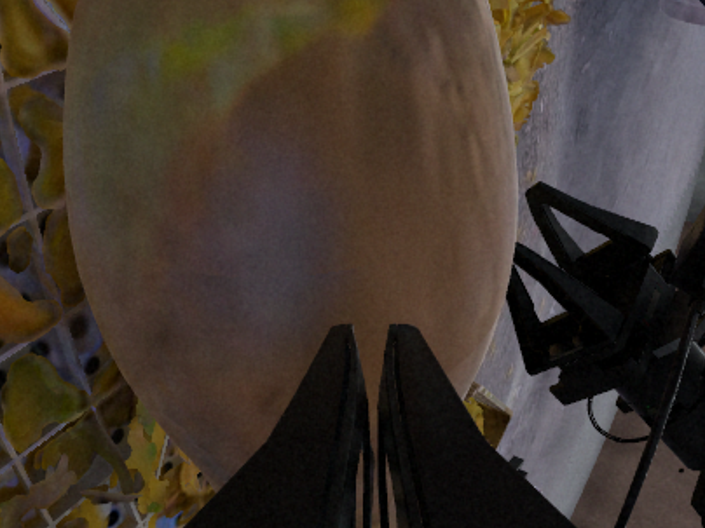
(1) How far is it, along the gripper's heading, from the fingertips to the surface at (217,142)?
(A) 3.9 cm
(B) 1.9 cm
(C) 2.7 cm
Solution: A
(2) Relative to my fingertips, how far to the side is the surface at (217,142)?
(A) left by 2.8 cm
(B) right by 2.8 cm
Solution: A
